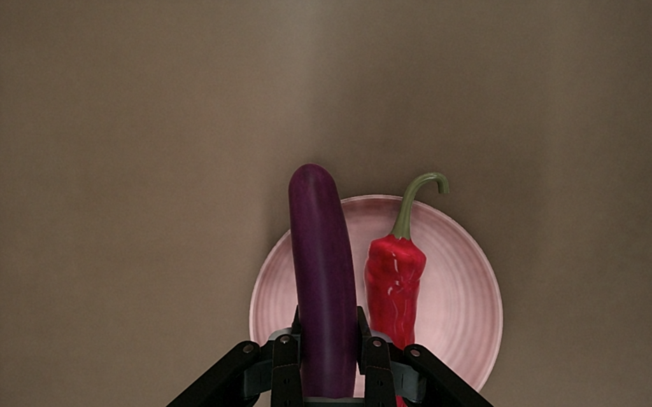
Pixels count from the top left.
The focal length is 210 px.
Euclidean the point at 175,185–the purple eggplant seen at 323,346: 181 mm
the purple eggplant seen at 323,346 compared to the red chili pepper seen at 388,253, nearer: the purple eggplant
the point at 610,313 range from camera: 194 mm
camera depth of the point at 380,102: 187 mm
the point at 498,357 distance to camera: 194 mm
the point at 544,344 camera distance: 194 mm
